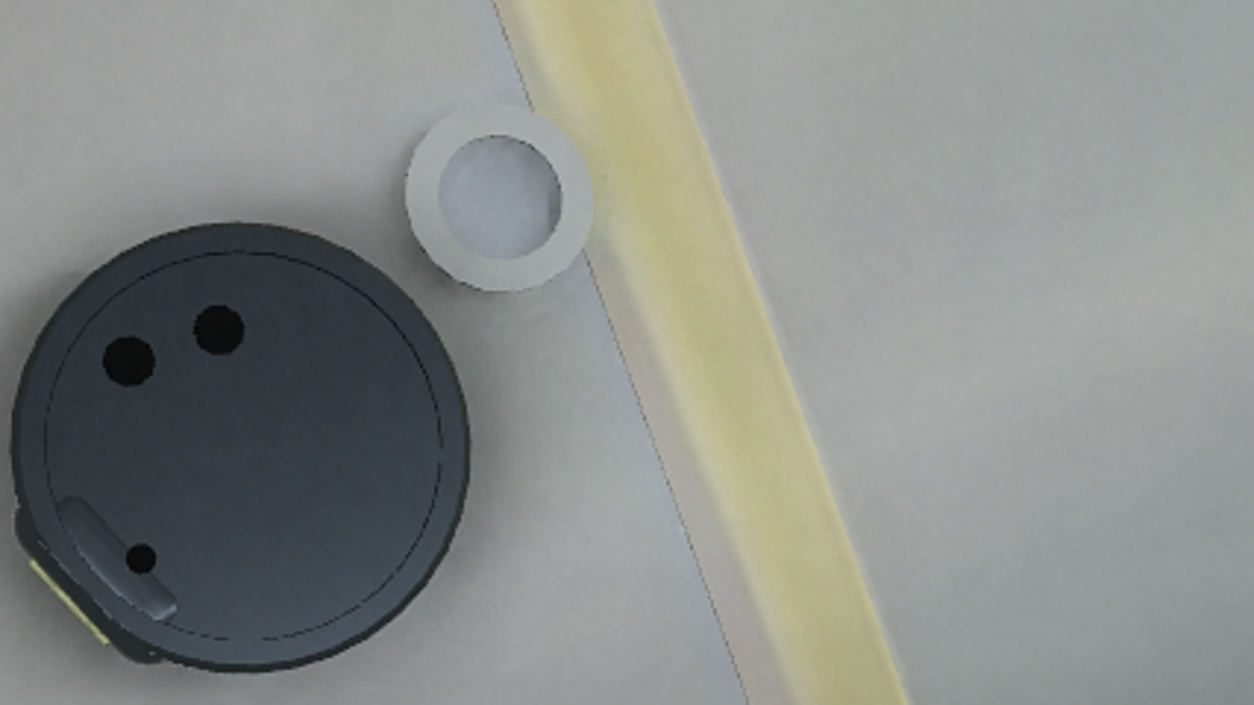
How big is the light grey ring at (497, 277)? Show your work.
Physical span ≈ 1.4 cm
Edges: (499, 102), (499, 293)
Span in the image = 293 - 102 = 191 px
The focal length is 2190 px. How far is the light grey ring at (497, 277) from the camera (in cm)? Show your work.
Depth = focal length * physical span / span in the image = 2190 * 1.4 / 191 = 16.1 cm
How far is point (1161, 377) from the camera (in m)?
0.174
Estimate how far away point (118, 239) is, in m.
0.154
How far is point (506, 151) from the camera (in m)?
0.162
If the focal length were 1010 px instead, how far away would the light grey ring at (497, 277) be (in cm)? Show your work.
Depth = focal length * physical span / span in the image = 1010 * 1.4 / 191 = 7.4 cm
